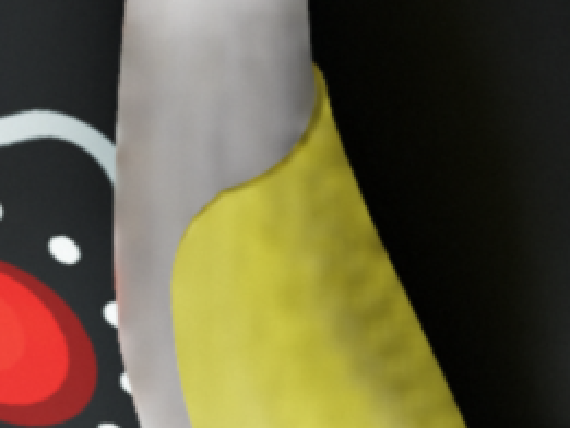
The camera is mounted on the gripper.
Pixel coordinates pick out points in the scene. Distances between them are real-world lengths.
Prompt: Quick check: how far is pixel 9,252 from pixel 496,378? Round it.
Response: 3 centimeters

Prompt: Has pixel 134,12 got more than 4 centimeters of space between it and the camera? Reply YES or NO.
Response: YES

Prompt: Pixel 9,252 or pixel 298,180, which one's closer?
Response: pixel 298,180

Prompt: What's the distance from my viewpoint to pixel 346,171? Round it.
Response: 9 centimeters

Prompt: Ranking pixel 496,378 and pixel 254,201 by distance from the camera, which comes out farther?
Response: pixel 496,378

